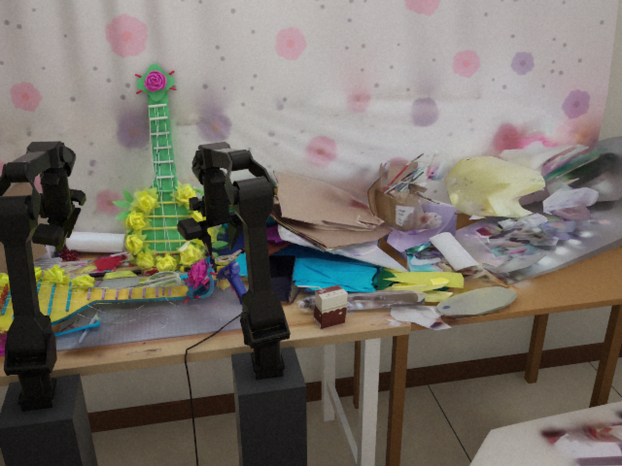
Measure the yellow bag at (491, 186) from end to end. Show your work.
True size ≈ 28.5 cm
Endpoints: (445, 185), (543, 188)
Size in the image = √((543 − 445)² + (188 − 185)²) = 98 px
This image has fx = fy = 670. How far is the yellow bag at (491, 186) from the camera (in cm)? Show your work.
Distance = focal length × true size ÷ size in the image = 670 × 28.5 ÷ 98 = 194.8 cm
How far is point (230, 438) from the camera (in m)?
2.273
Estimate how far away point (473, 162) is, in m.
2.041
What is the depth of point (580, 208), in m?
1.961
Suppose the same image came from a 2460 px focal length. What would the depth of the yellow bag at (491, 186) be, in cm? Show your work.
Distance = focal length × true size ÷ size in the image = 2460 × 28.5 ÷ 98 = 715.4 cm
